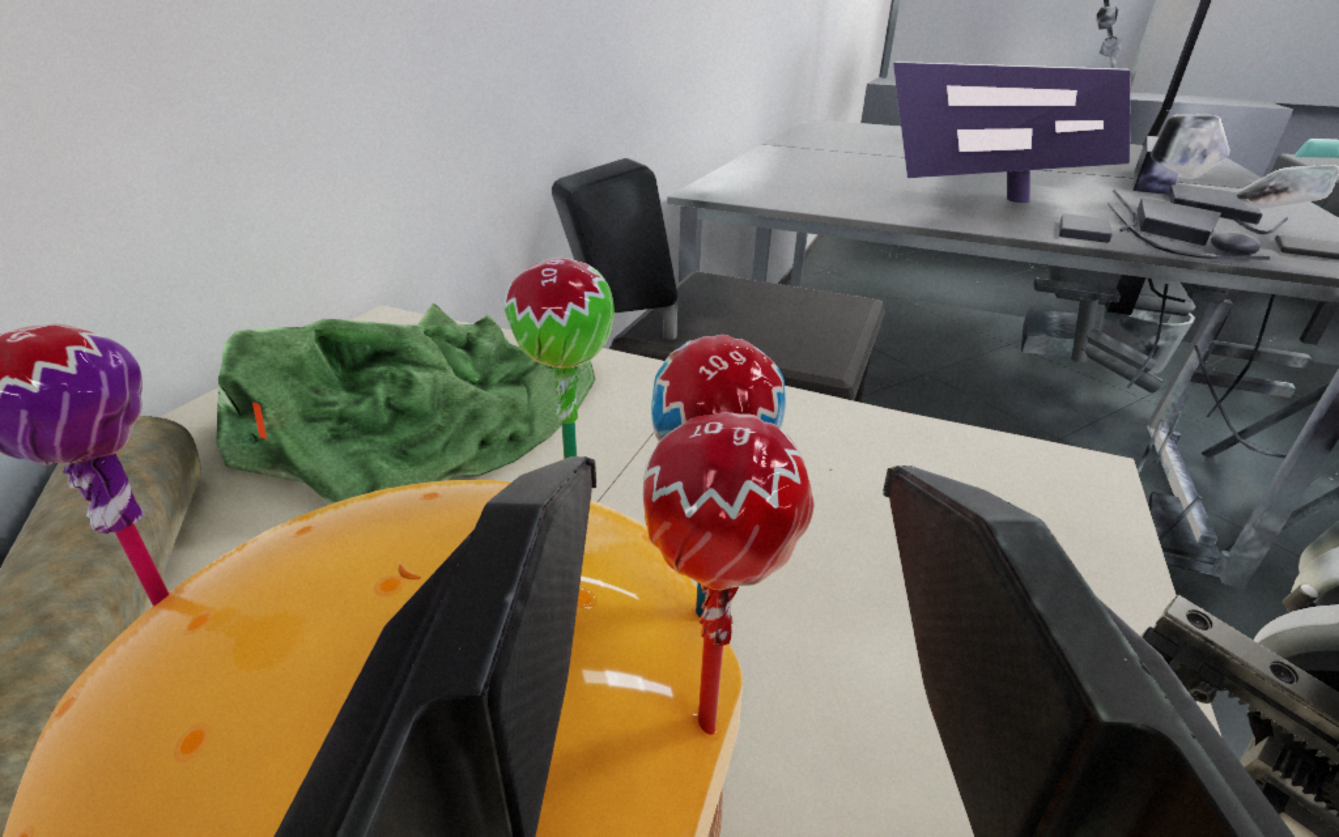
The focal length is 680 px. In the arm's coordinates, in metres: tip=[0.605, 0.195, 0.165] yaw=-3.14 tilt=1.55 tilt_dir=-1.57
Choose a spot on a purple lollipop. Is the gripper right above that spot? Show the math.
Purple lollipop: pixel (69, 375)
Where the gripper would land: (713, 734)
Error right in the image ≈ -0.122 m
Error up in the image ≈ 0.020 m
Image right, in the arm's axes = (cos(yaw), sin(yaw)) = (cos(-3.14), sin(-3.14)) = (-1.000, -0.002)
Image up, in the arm's axes = (-sin(yaw), cos(yaw)) = (0.002, -1.000)
Move = error right · image right + error up · image up = -0.122 · (-1.000, -0.002) + 0.020 · (0.002, -1.000) = (0.122, -0.020) m
Target = tip + move = (0.605, 0.195) + (0.122, -0.020) = (0.727, 0.175) m
Length of the move = √(0.122² + (-0.020)²) = 0.124 m
Lined up (within 0.02 m)? 0.124 ≥ 0.02, so no
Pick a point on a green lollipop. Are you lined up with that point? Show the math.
Green lollipop: pixel (573, 322)
Where the gripper would land: (713, 734)
Error right in the image ≈ -0.036 m
Error up in the image ≈ 0.062 m
Image right, in the arm's axes = (cos(yaw), sin(yaw)) = (cos(-3.14), sin(-3.14)) = (-1.000, -0.002)
Image up, in the arm's axes = (-sin(yaw), cos(yaw)) = (0.002, -1.000)
Move = error right · image right + error up · image up = -0.036 · (-1.000, -0.002) + 0.062 · (0.002, -1.000) = (0.036, -0.062) m
Target = tip + move = (0.605, 0.195) + (0.036, -0.062) = (0.641, 0.133) m
Length of the move = √(0.036² + (-0.062)²) = 0.072 m
Lined up (within 0.02 m)? 0.072 ≥ 0.02, so no
